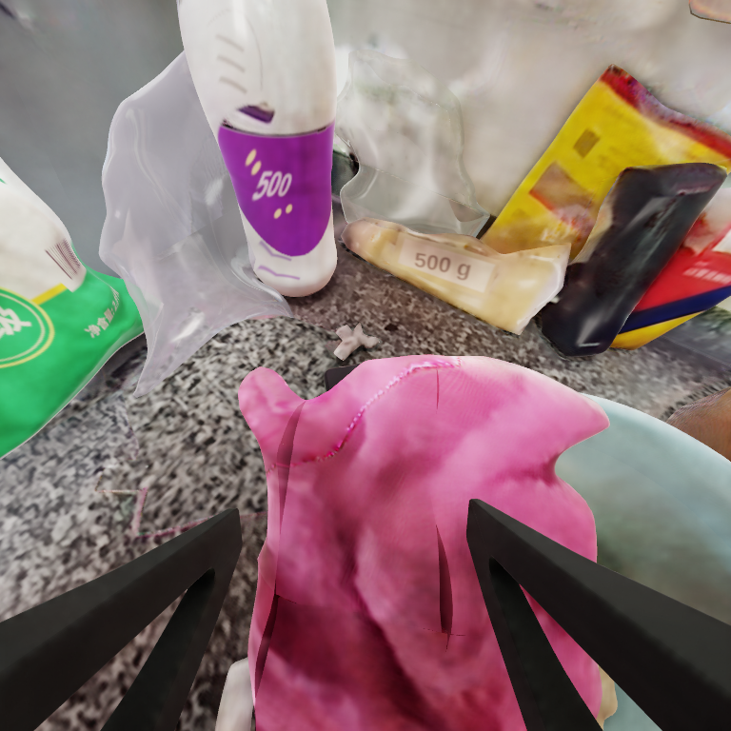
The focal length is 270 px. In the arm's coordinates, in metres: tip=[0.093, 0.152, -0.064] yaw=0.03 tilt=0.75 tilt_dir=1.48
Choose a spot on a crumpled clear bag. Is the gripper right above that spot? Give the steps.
Crumpled clear bag: at (376, 123)
Going straight down, the gripper lands at: (350, 521)
Offset right in the picture ≈ 0.020 m
Offset up in the picture ≈ 0.395 m
Picture right, in the arm's axes = (cos(yaw), sin(yaw)) = (cos(0.03), sin(0.03)) = (1.000, 0.030)
Picture up, in the arm's axes = (-sin(yaw), cos(yaw)) = (-0.030, 1.000)
Move = offset right · picture right + offset up · picture up = 0.020 · (1.000, 0.030) + 0.395 · (-0.030, 1.000) = (0.008, 0.396) m
Target = tip + move = (0.093, 0.152) + (0.008, 0.396) = (0.101, 0.548) m
Distance to move = √(0.008² + 0.396²) = 0.396 m
Lined up (within 0.02 m)? 0.396 ≥ 0.02, so no
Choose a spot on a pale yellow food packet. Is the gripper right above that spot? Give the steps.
Pale yellow food packet: at (514, 276)
Going straight down, the gripper lands at: (350, 521)
Offset right in the picture ≈ 0.188 m
Offset up in the picture ≈ 0.246 m
Picture right, in the arm's axes = (cos(yaw), sin(yaw)) = (cos(0.03), sin(0.03)) = (1.000, 0.030)
Picture up, in the arm's axes = (-sin(yaw), cos(yaw)) = (-0.030, 1.000)
Move = offset right · picture right + offset up · picture up = 0.188 · (1.000, 0.030) + 0.246 · (-0.030, 1.000) = (0.181, 0.252) m
Target = tip + move = (0.093, 0.152) + (0.181, 0.252) = (0.274, 0.404) m
Distance to move = √(0.181² + 0.252²) = 0.310 m
Lined up (within 0.02 m)? 0.310 ≥ 0.02, so no
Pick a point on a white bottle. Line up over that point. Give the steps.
White bottle: at (268, 125)
Going straight down, the gripper lands at: (350, 521)
Offset right in the picture ≈ -0.060 m
Offset up in the picture ≈ 0.223 m
Picture right, in the arm's axes = (cos(yaw), sin(yaw)) = (cos(0.03), sin(0.03)) = (1.000, 0.030)
Picture up, in the arm's axes = (-sin(yaw), cos(yaw)) = (-0.030, 1.000)
Move = offset right · picture right + offset up · picture up = -0.060 · (1.000, 0.030) + 0.223 · (-0.030, 1.000) = (-0.067, 0.221) m
Target = tip + move = (0.093, 0.152) + (-0.067, 0.221) = (0.026, 0.373) m
Distance to move = √((-0.067)² + 0.221²) = 0.231 m
Lined up already (within 0.02 m)? 0.231 ≥ 0.02, so no
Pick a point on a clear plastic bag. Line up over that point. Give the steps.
Clear plastic bag: at (207, 286)
Going straight down, the gripper lands at: (350, 521)
Offset right in the picture ≈ -0.118 m
Offset up in the picture ≈ 0.169 m
Picture right, in the arm's axes = (cos(yaw), sin(yaw)) = (cos(0.03), sin(0.03)) = (1.000, 0.030)
Picture up, in the arm's axes = (-sin(yaw), cos(yaw)) = (-0.030, 1.000)
Move = offset right · picture right + offset up · picture up = -0.118 · (1.000, 0.030) + 0.169 · (-0.030, 1.000) = (-0.123, 0.165) m
Target = tip + move = (0.093, 0.152) + (-0.123, 0.165) = (-0.030, 0.317) m
Distance to move = √((-0.123)² + 0.165²) = 0.206 m
Lined up already (within 0.02 m)? 0.206 ≥ 0.02, so no
